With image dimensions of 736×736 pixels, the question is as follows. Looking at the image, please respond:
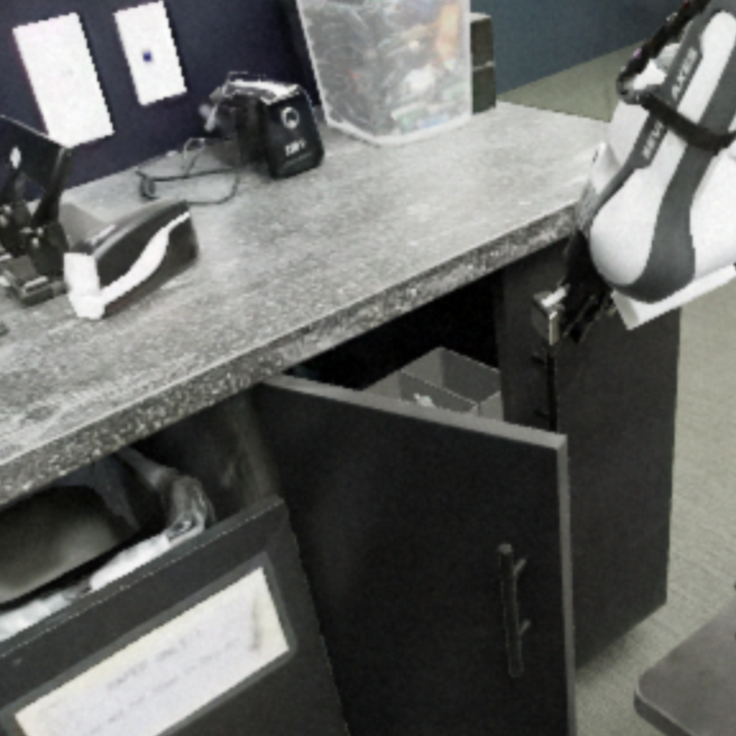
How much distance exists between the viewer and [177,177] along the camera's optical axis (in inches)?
50.58

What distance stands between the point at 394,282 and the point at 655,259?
0.285m

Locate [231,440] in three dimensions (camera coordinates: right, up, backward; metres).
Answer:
(-0.137, -0.079, -0.952)

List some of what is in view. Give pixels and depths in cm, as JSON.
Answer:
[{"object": "open cabinet door", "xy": [481, 632], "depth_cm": 87.9}, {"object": "black hole punch", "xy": [21, 267], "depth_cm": 108.1}, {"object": "clear plastic tub", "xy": [402, 42], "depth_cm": 124.0}]

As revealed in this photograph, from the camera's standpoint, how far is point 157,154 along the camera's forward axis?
141.6cm

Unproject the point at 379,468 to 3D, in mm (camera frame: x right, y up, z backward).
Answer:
(12, -95, -845)

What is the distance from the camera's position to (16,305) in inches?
40.34

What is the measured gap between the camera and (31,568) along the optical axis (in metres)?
1.261

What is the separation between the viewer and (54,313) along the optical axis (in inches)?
39.03

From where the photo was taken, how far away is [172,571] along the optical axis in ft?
2.936

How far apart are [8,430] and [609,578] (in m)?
0.925

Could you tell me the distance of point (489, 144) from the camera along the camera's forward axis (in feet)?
4.106

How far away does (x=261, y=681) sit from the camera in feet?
3.319
